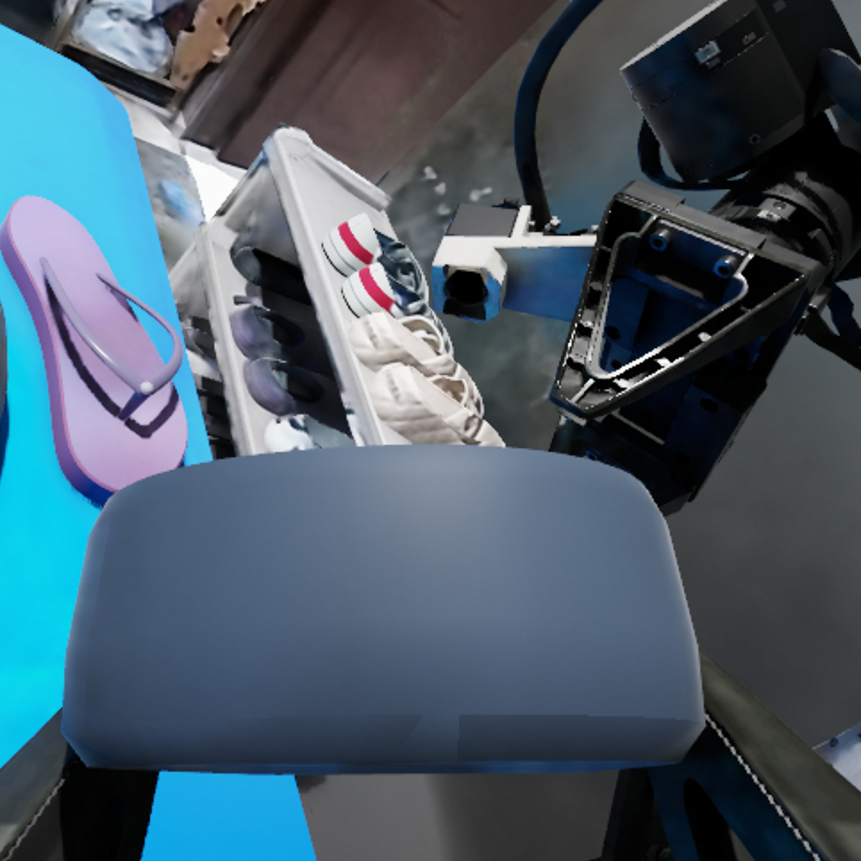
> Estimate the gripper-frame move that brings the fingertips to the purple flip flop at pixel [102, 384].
Go 182 mm to the left, 140 mm down and 312 mm forward.
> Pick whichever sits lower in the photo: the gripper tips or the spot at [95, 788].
The spot at [95, 788] is lower in the photo.
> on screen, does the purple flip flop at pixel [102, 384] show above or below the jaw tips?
The purple flip flop at pixel [102, 384] appears above the jaw tips in the image.
